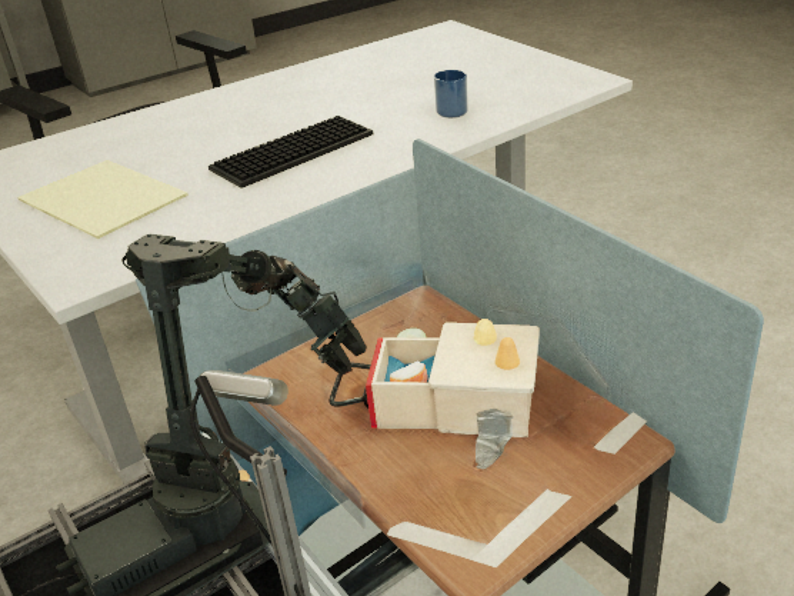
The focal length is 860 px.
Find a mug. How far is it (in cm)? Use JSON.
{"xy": [447, 92], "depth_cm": 205.6}
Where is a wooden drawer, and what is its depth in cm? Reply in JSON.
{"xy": [390, 402], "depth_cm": 125.7}
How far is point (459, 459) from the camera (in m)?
1.231
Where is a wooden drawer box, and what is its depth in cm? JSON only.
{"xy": [471, 409], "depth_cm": 124.5}
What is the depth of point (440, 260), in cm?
155.9
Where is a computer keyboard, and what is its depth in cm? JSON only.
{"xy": [344, 130], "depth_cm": 199.7}
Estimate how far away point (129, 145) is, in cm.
199.9
